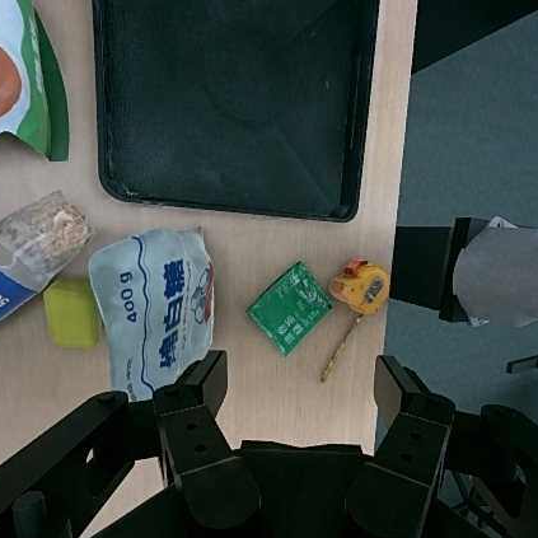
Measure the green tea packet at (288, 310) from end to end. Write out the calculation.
Physical span ≈ 9.5 cm
Opposite edges: (266, 333), (316, 283)
Span in pixels = √((316 − 266)² + (333 − 283)²) = 71 px
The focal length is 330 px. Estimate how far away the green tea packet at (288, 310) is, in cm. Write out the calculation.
Distance = focal length × physical span ÷ span in pixels = 330 × 9.5 ÷ 71 = 44.2 cm
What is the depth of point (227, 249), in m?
0.379
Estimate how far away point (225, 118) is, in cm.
34.5
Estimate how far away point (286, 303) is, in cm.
42.0
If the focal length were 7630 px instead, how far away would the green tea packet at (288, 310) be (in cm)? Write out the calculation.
Distance = focal length × physical span ÷ span in pixels = 7630 × 9.5 ÷ 71 = 1020.9 cm
